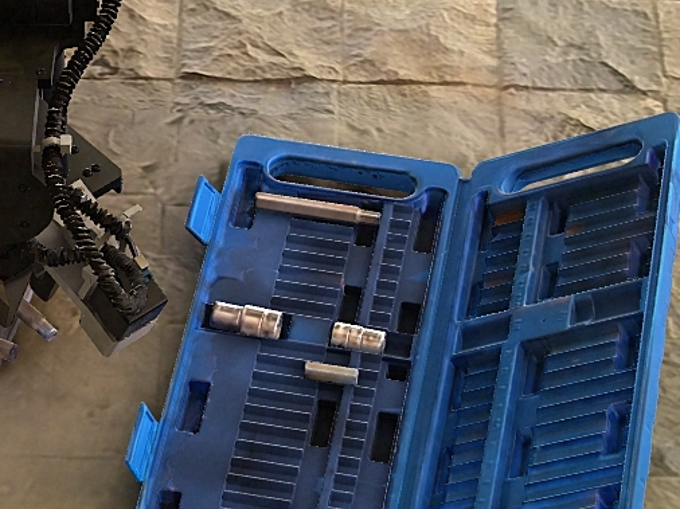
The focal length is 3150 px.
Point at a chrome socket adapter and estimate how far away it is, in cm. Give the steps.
Location: (251, 318)
Endpoints: (211, 314), (281, 325)
Size in the image = √((281 - 211)² + (325 - 314)²) = 71 px
Actual size ≈ 4.1 cm
Depth = focal length × actual size / size in the image = 3150 × 4.1 / 71 = 181.9 cm
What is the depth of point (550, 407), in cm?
169.8
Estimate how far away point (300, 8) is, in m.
2.017
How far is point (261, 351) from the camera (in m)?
1.778
